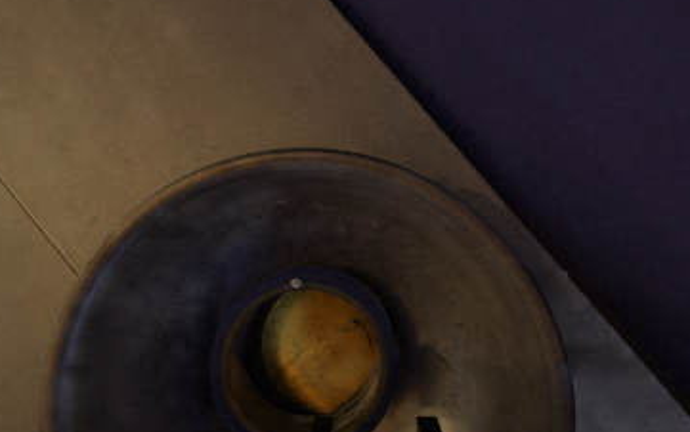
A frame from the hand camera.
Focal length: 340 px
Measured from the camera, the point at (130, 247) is 13.9 centimeters away.
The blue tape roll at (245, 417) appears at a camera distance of 17.3 centimeters.
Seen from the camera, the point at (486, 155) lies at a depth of 20.7 centimeters.
